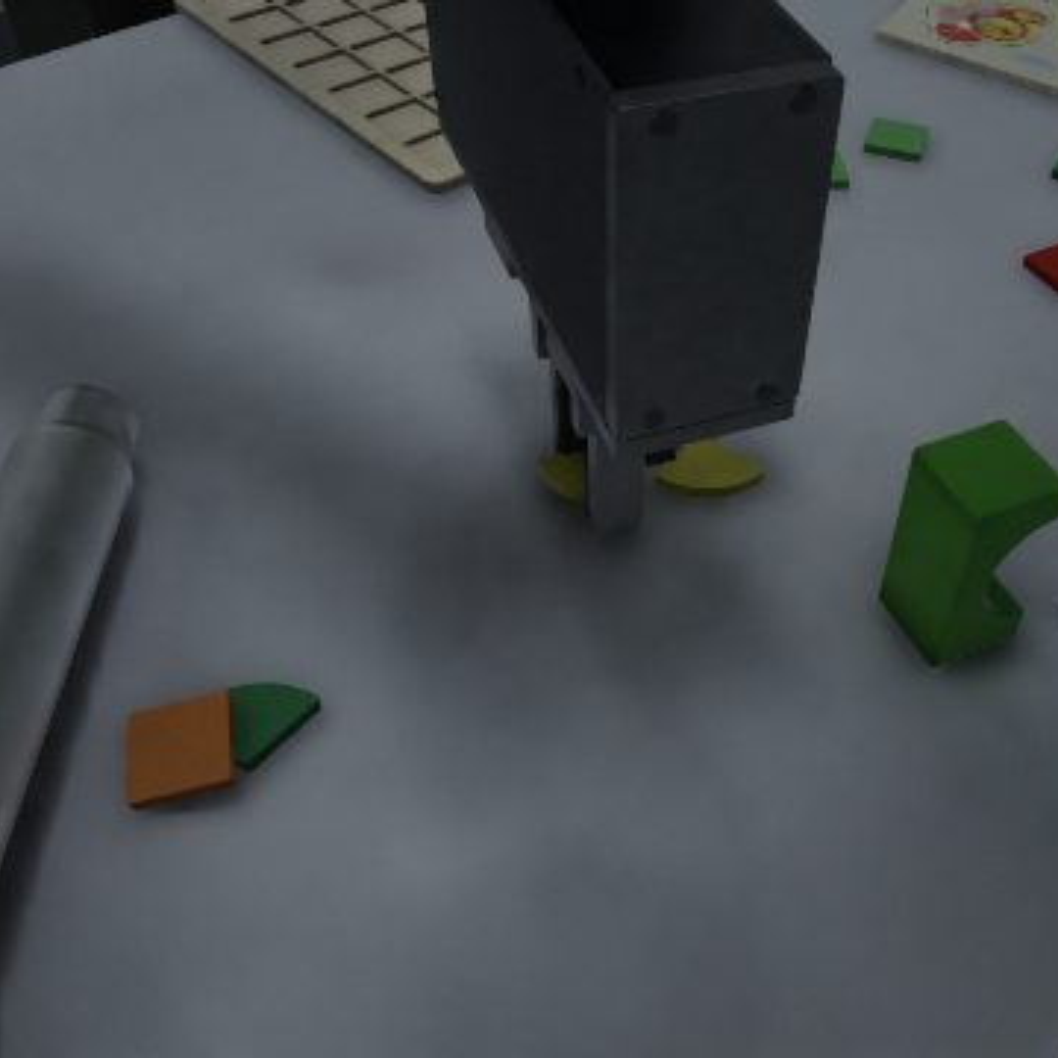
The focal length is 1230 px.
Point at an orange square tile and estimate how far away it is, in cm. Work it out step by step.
Pixel: (166, 750)
Edge pixels: (126, 763), (234, 737)
Span in the image = sqrt((234 - 126)**2 + (763 - 737)**2) = 111 px
Actual span ~ 2.7 cm
Distance from the camera = focal length * actual span / span in the image = 1230 * 2.7 / 111 = 29.9 cm
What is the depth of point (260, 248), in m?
0.472
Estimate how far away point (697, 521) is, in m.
0.384
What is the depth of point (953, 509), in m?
0.311
